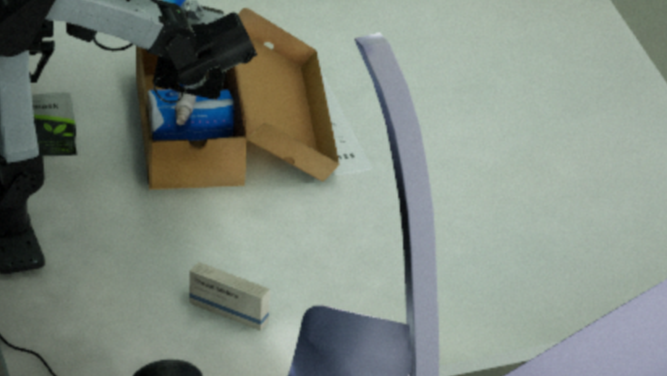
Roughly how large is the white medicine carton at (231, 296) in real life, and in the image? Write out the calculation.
Actual size: about 12.3 cm
Opposite edges: (189, 280), (268, 311)
Size in pixels = sqrt((268 - 189)^2 + (311 - 280)^2) = 85 px
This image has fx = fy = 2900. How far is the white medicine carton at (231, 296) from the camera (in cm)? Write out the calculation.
Depth = focal length * actual size / size in pixels = 2900 * 12.3 / 85 = 419.6 cm
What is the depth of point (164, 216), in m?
4.35
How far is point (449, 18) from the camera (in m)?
4.80
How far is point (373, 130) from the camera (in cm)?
454.9
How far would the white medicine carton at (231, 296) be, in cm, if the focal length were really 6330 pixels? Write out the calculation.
Depth = focal length * actual size / size in pixels = 6330 * 12.3 / 85 = 916.0 cm
